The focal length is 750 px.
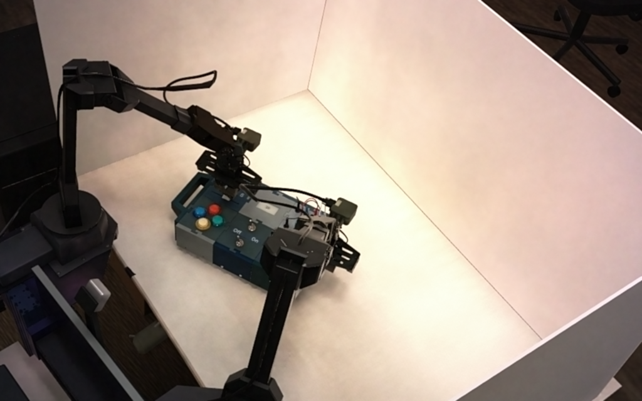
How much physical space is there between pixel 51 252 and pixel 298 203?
55.4cm

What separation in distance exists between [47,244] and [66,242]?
0.048 m

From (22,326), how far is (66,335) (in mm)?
134

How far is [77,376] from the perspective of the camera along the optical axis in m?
1.464

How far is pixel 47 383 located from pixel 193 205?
49.8 centimetres

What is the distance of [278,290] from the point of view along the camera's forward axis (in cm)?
117.2

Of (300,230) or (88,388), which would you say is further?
(88,388)

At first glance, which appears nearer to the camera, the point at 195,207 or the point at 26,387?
the point at 26,387

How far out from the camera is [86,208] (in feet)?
5.223

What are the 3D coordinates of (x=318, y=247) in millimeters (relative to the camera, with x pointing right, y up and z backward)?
(-4, -75, -1194)

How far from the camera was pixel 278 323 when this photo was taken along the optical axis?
1.201 meters

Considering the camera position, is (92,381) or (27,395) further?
(27,395)

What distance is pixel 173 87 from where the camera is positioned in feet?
4.650

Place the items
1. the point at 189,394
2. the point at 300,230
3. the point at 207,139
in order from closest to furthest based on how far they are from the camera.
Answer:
1. the point at 300,230
2. the point at 189,394
3. the point at 207,139

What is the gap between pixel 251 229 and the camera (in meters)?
1.731

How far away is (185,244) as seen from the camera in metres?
1.749

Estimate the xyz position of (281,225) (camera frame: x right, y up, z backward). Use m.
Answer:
(-0.091, -0.058, -1.753)

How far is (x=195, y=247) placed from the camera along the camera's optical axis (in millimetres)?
1737

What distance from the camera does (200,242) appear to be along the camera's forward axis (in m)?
1.713

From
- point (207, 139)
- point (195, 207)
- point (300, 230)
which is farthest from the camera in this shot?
point (195, 207)

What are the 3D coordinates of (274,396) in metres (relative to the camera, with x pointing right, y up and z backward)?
(-0.078, -0.331, -1.271)

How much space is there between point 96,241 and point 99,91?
0.413 metres

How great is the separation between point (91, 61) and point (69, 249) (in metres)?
0.419
